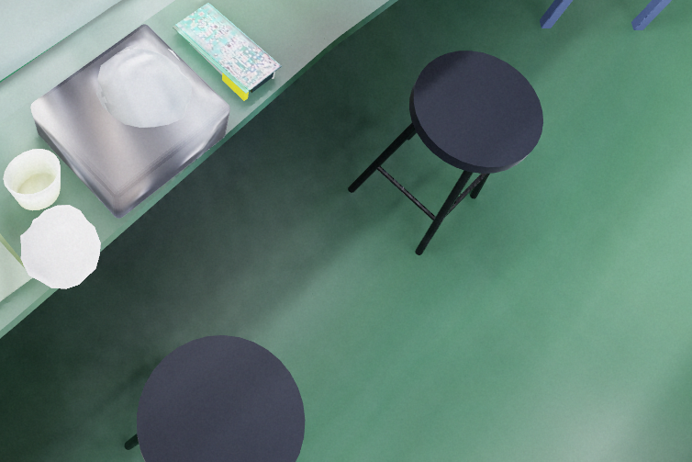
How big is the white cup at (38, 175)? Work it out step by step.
Physical span: about 7.3 cm
Opposite edges: (13, 196), (58, 160)
Span in the image = sqrt((58 - 13)^2 + (196 - 160)^2) = 58 px
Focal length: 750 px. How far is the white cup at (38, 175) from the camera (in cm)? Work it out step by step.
Distance = focal length * physical span / span in the image = 750 * 7.3 / 58 = 94.4 cm
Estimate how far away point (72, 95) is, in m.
1.004
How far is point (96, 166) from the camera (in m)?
0.967
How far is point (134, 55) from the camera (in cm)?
102.8
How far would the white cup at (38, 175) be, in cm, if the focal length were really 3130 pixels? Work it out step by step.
Distance = focal length * physical span / span in the image = 3130 * 7.3 / 58 = 393.9 cm
